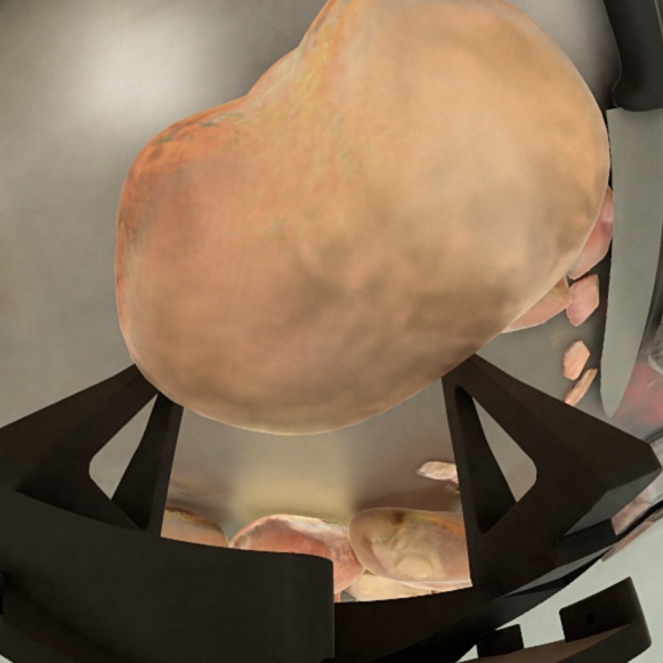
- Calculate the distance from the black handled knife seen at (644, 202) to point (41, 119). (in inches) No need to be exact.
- Approx. 12 inches.
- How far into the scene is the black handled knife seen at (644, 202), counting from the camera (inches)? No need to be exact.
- Approx. 5 inches.
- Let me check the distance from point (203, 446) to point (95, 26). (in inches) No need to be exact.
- Approx. 11 inches.
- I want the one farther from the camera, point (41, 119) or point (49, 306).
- Point (49, 306).
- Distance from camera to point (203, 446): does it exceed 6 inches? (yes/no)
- Yes.
